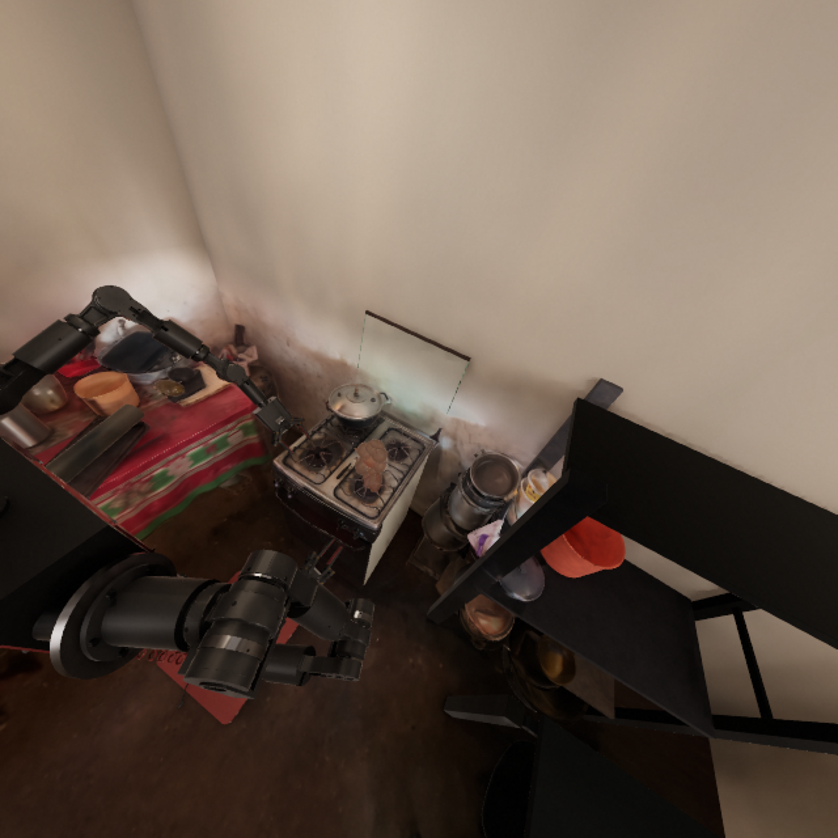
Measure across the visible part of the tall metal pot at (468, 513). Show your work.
True size ≈ 21.7 cm
Opposite edges: (453, 490), (489, 519)
Size in pixels = √((489 − 453)² + (519 − 490)²) = 46 px
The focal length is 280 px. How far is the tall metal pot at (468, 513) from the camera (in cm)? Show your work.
Depth = focal length × true size / size in pixels = 280 × 21.7 / 46 = 132.1 cm
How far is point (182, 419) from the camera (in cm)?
133.4
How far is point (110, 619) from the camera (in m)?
0.414
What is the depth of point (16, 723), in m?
1.177
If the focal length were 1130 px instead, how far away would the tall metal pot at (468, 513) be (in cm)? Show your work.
Depth = focal length × true size / size in pixels = 1130 × 21.7 / 46 = 533.1 cm
